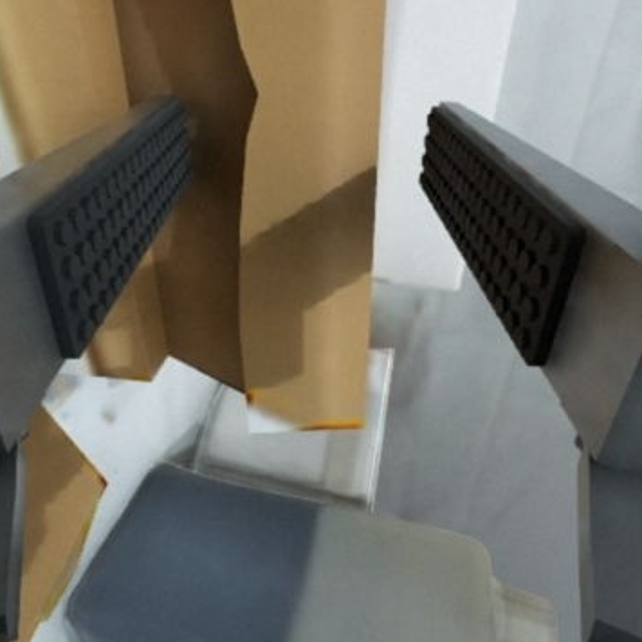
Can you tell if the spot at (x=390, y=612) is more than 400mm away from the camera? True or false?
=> false
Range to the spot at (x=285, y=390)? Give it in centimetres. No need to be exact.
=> Around 14cm.
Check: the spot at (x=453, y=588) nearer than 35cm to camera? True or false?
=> true
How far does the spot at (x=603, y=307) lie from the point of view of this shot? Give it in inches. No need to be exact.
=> About 2in from the camera.
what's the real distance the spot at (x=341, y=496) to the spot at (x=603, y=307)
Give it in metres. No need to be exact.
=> Close to 0.28m.
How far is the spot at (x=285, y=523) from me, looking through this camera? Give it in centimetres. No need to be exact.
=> The depth is 27cm.
